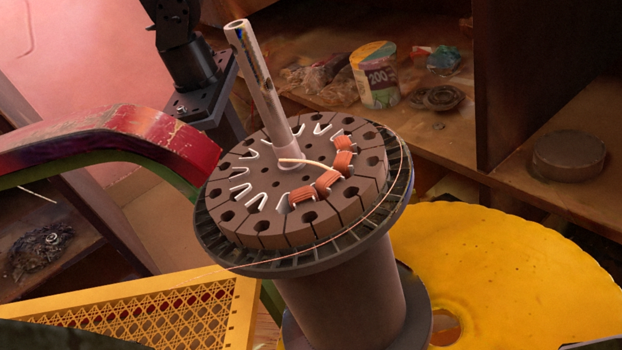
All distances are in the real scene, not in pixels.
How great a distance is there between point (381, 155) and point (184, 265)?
1088mm

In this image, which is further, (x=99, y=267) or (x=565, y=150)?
(x=99, y=267)

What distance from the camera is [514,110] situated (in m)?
0.516

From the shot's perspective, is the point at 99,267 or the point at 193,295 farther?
the point at 99,267

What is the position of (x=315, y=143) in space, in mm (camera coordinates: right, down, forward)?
(4, -23, 289)

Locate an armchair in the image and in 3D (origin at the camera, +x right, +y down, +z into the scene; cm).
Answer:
[151, 287], at (-18.6, 13.3, 47.7)

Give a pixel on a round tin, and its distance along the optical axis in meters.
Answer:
(563, 150), 0.499 meters

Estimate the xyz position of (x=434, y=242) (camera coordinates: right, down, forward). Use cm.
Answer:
(14.2, 7.7, 44.4)

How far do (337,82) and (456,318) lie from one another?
1.833 feet

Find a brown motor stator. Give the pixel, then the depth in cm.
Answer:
[309, 179], 25.9 cm

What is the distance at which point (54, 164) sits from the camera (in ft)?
1.351

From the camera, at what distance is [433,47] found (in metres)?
0.886

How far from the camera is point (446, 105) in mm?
659

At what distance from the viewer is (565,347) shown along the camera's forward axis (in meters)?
0.079

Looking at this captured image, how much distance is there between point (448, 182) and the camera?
1.061 meters

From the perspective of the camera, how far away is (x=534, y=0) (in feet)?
1.470

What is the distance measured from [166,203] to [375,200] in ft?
4.515

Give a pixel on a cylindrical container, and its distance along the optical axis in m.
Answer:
[384,93], 0.727 m

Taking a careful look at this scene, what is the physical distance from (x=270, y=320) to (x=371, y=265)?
2.497 feet

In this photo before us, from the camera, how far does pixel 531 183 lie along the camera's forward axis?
50.8 centimetres
